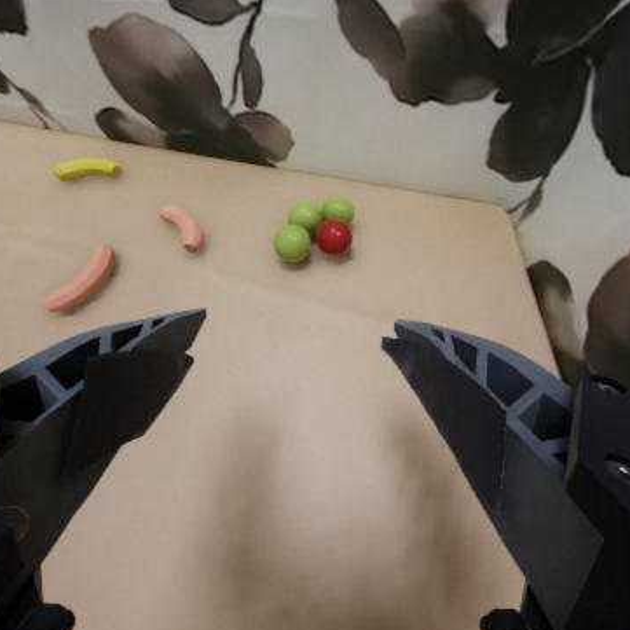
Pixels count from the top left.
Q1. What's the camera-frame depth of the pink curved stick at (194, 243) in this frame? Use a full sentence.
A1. The pink curved stick at (194, 243) is at a depth of 25.4 centimeters.

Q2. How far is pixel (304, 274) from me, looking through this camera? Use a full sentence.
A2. As far as I can tell, pixel (304, 274) is 26.3 centimeters from the camera.

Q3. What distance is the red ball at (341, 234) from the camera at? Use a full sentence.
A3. The red ball at (341, 234) appears at a camera distance of 24.5 centimeters.

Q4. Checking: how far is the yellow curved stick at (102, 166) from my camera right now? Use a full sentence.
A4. Relative to the camera, the yellow curved stick at (102, 166) sits at a depth of 29.3 centimeters.

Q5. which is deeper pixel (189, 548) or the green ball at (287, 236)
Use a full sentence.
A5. Of pixel (189, 548) and the green ball at (287, 236), the more distant from the viewpoint is the green ball at (287, 236).

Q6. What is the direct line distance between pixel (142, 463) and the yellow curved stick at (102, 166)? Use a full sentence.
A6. The actual distance between pixel (142, 463) and the yellow curved stick at (102, 166) is close to 30.3 centimeters.

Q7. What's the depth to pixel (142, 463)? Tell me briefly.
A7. In camera coordinates, pixel (142, 463) has a depth of 19.6 centimeters.

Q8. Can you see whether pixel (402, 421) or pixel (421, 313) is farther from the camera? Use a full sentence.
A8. Between pixel (421, 313) and pixel (402, 421), the one that lies farther from the camera is pixel (421, 313).

